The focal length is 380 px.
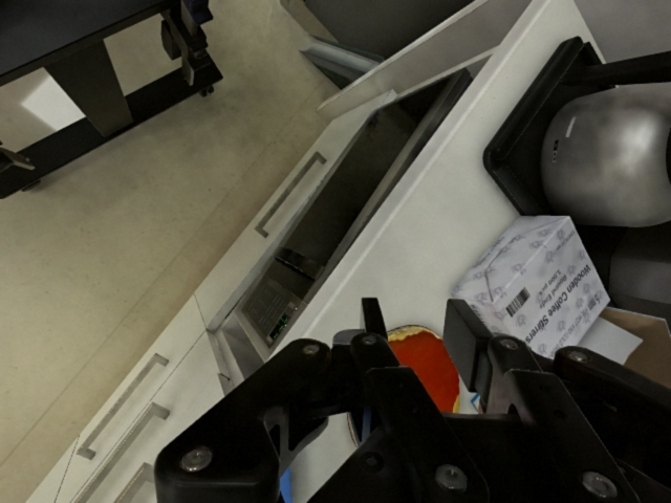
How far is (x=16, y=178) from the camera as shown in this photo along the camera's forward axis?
86.4 centimetres

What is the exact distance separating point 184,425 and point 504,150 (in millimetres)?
543

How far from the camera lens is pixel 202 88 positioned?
1.005 m

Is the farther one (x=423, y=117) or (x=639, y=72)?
(x=423, y=117)

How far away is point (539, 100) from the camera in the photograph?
44.9 centimetres

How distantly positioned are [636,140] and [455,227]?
19.5 centimetres

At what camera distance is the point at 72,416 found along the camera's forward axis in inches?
41.66

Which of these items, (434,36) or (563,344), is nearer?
(563,344)

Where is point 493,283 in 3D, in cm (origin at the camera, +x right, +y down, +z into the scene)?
(17.5, 3.5, 41.9)

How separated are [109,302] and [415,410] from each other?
118.6cm

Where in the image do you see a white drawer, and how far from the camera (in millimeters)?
[175, 333], 920 millimeters

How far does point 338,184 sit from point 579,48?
1.305 ft

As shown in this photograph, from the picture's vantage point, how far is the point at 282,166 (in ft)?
4.025

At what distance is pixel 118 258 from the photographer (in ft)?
3.489

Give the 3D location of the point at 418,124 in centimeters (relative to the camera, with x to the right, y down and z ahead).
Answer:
(12.7, -19.3, 57.3)

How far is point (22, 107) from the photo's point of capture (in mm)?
942

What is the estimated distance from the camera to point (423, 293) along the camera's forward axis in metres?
0.440

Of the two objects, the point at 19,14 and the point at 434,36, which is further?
the point at 434,36
